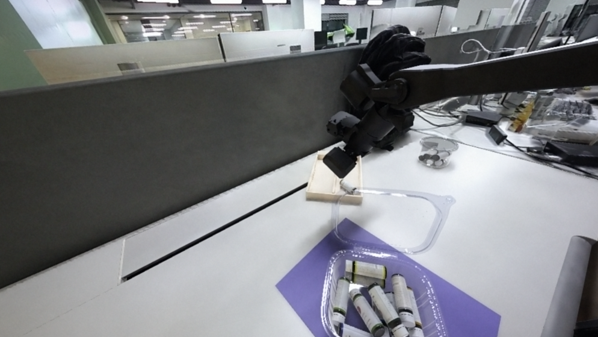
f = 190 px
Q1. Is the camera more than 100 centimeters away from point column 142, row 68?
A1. No

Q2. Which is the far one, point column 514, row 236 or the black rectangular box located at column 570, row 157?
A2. The black rectangular box located at column 570, row 157

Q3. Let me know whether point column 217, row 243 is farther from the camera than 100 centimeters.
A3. No

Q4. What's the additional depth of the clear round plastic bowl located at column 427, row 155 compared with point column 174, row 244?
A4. 19.5 centimeters

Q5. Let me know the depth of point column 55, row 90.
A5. 37.6 centimeters

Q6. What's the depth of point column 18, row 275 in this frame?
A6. 45.6 centimeters

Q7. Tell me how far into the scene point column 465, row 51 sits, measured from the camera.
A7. 137.6 centimeters

